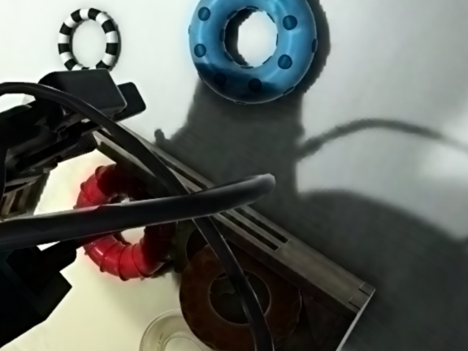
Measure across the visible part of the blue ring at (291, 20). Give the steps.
True size ≈ 9.4 cm
Opposite edges: (195, 8), (309, 65)
Apparent size = sqrt((309 - 195)^2 + (65 - 8)^2) = 127 px
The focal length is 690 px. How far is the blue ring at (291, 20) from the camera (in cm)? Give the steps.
Depth = focal length * true size / apparent size = 690 * 9.4 / 127 = 51.1 cm
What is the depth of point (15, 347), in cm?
65.7
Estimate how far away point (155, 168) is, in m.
0.26
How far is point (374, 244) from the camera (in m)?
0.49
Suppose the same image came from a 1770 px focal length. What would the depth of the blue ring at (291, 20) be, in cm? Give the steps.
Depth = focal length * true size / apparent size = 1770 * 9.4 / 127 = 131.0 cm
